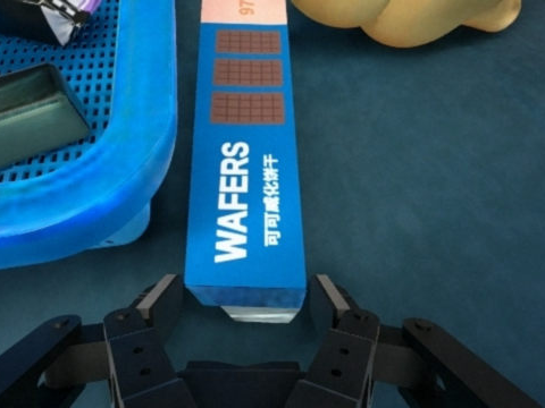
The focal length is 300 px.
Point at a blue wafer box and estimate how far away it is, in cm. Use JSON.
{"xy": [256, 231], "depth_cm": 11.6}
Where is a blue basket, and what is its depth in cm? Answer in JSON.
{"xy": [139, 125], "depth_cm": 7.4}
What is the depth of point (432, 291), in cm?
15.7
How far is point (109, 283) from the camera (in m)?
0.157
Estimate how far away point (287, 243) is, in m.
0.113
